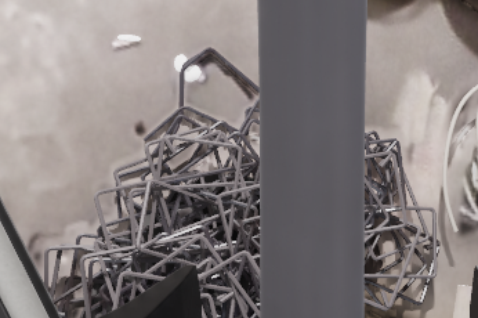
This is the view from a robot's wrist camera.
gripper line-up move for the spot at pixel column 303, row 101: 0.007 metres left, then 0.042 metres up
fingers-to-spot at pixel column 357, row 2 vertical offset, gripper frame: 0.061 metres up
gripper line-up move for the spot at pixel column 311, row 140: 0.005 metres left, then 0.035 metres up
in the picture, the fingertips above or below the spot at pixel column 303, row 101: below
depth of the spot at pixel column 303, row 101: 0.154 metres
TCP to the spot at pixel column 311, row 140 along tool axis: 0.007 metres
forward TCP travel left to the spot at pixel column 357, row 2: 0.022 metres
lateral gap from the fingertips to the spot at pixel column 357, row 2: 0.005 metres right
